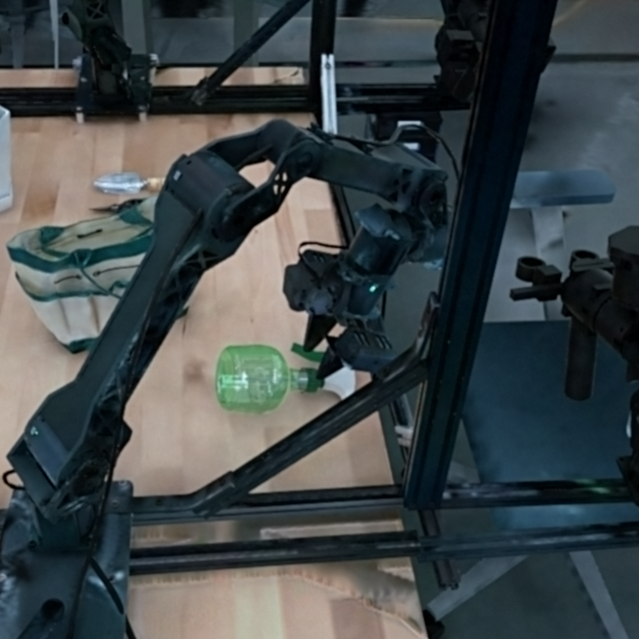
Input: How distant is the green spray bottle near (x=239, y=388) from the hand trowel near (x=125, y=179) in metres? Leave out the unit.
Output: 0.541
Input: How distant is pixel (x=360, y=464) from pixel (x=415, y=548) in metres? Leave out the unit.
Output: 0.129
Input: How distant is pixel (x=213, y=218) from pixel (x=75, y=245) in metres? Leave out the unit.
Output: 0.456
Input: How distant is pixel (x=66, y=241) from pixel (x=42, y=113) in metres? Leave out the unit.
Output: 0.520
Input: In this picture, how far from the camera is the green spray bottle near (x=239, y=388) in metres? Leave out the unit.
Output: 0.984
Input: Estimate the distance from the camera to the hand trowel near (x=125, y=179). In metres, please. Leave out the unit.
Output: 1.383
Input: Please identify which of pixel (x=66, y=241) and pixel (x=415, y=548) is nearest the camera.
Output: pixel (x=415, y=548)
